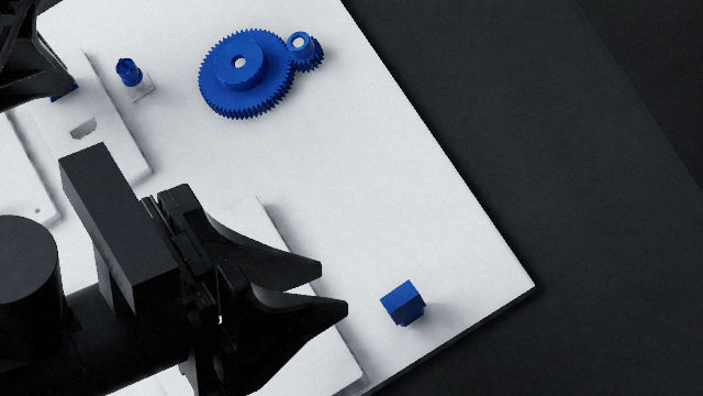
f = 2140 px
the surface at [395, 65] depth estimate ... 1.36 m
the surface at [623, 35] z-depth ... 2.33 m
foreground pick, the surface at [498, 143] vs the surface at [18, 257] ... the surface at [18, 257]
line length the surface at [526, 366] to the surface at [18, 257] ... 0.33 m
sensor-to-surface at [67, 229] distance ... 1.36 m
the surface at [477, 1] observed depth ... 1.37 m
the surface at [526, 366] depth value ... 1.23 m
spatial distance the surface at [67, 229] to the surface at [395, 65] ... 0.23 m
